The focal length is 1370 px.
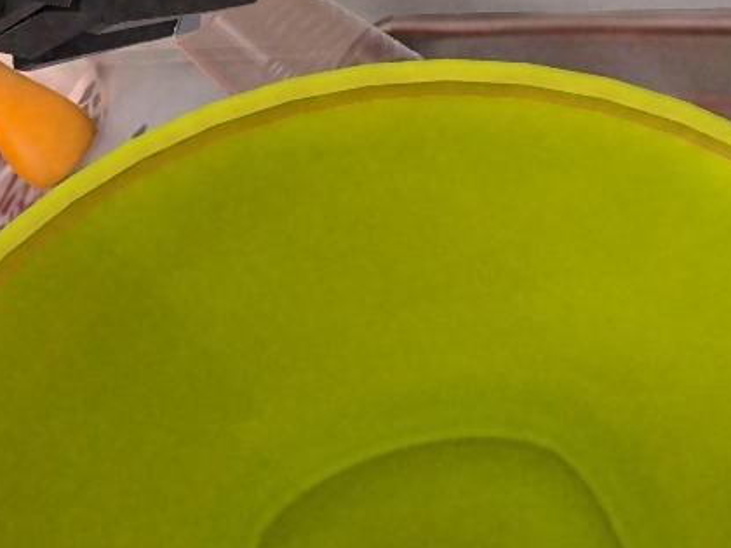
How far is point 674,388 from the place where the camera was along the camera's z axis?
0.140m

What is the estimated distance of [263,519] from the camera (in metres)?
0.203

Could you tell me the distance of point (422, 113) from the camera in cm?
9.5

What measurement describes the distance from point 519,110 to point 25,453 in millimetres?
49

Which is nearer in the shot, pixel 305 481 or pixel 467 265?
pixel 467 265

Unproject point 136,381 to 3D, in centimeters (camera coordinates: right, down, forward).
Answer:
(-2.0, 0.9, 12.2)

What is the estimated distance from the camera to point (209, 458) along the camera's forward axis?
0.158 metres

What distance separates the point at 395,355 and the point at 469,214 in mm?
45

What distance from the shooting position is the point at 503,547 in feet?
0.677

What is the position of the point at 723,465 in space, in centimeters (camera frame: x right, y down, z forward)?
(3.7, 2.0, 14.2)

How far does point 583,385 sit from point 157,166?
8.4 centimetres

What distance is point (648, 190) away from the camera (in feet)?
0.332

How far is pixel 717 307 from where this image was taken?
0.376ft

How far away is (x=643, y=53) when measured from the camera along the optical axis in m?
0.616

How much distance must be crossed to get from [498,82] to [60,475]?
56mm

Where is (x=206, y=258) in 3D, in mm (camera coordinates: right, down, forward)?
(-13, -1, 110)

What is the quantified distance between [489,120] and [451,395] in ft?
0.291

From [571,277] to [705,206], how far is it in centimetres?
2.8

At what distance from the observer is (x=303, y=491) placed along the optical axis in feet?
0.687
